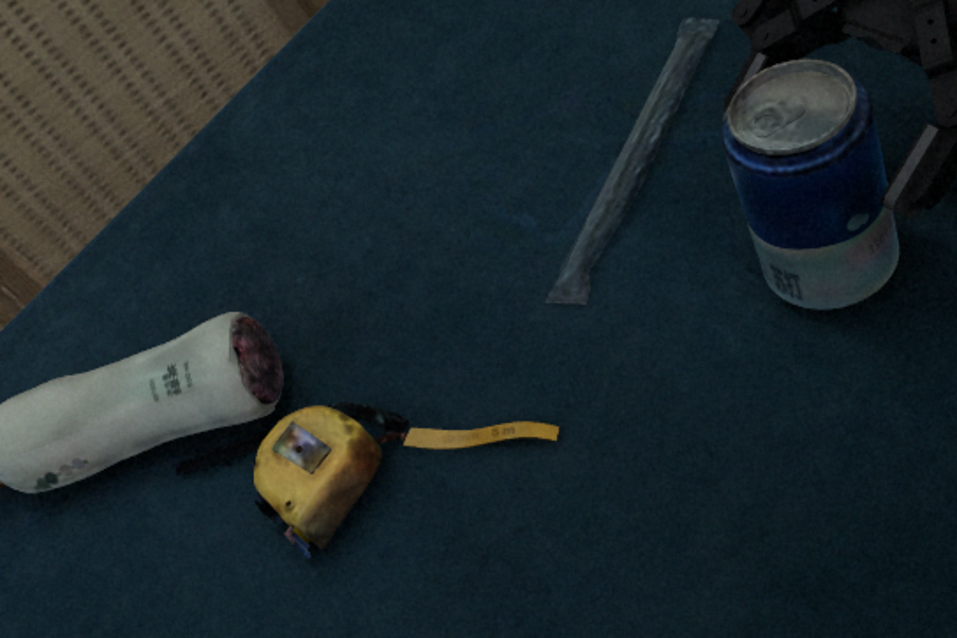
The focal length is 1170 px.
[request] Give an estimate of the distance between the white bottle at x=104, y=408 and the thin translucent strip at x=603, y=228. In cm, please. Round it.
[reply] 31 cm
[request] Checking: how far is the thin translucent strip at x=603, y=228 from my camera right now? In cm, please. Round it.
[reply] 65 cm
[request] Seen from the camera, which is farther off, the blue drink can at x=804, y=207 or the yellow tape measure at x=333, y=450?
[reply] the yellow tape measure
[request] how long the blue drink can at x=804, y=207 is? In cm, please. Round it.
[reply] 12 cm
